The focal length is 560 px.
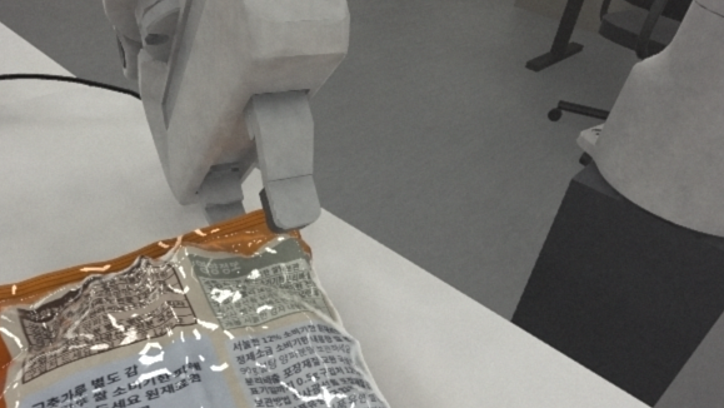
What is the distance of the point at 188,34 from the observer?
24.6 cm

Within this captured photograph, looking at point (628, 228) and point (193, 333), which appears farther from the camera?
point (628, 228)

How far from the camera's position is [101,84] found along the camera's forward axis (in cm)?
41.8

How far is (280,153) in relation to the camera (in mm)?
206

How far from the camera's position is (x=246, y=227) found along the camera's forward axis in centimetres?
26.8

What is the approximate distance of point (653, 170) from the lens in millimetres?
426

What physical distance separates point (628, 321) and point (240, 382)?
39.6 centimetres

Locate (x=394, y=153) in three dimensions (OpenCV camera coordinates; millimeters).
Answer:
(115, -180, 2005)

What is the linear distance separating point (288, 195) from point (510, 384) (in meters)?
0.15

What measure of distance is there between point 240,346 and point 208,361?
0.038 feet

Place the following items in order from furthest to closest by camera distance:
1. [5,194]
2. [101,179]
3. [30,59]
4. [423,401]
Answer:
[30,59]
[101,179]
[5,194]
[423,401]

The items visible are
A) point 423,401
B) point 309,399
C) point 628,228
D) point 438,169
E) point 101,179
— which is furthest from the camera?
point 438,169

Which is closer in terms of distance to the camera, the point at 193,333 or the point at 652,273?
the point at 193,333

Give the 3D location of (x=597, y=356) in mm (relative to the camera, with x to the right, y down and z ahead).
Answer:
(211, 137, 507)

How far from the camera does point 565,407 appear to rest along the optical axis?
27.0 cm

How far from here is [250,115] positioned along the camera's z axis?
0.678ft

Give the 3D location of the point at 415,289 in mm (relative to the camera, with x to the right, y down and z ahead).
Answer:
(31, 49, 322)

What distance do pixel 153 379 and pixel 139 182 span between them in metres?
0.22

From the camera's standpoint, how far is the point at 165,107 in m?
0.32

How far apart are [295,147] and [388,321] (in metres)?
0.13

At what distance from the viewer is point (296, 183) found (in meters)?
0.21

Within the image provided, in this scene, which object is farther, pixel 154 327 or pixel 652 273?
pixel 652 273

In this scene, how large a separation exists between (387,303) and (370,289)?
13 millimetres
